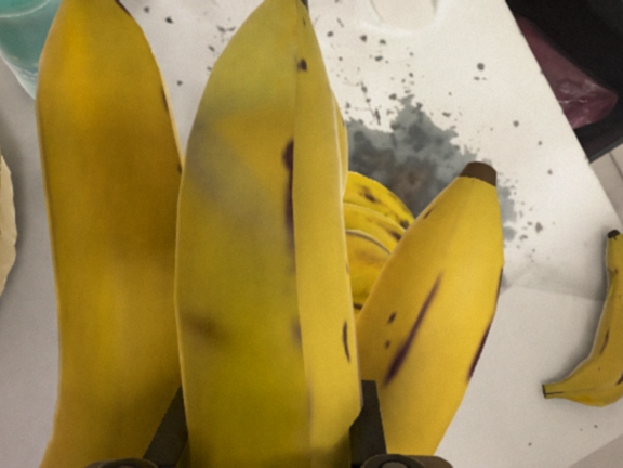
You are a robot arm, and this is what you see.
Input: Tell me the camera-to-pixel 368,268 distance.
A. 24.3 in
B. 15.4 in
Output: B.
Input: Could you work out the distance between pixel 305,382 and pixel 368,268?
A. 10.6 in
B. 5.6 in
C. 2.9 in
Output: A.
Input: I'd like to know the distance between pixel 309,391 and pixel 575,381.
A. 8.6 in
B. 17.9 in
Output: B.
